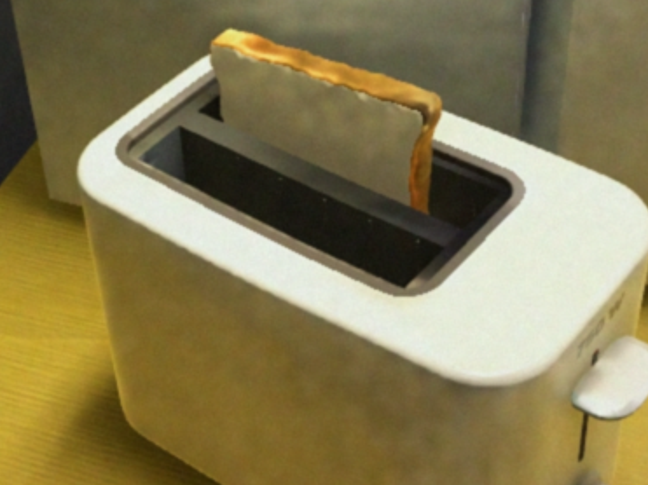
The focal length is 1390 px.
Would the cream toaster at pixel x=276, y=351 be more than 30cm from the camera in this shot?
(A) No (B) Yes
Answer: B
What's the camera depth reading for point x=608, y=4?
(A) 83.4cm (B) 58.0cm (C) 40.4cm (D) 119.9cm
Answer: B
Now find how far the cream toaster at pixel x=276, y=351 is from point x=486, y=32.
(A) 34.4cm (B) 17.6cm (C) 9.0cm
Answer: B
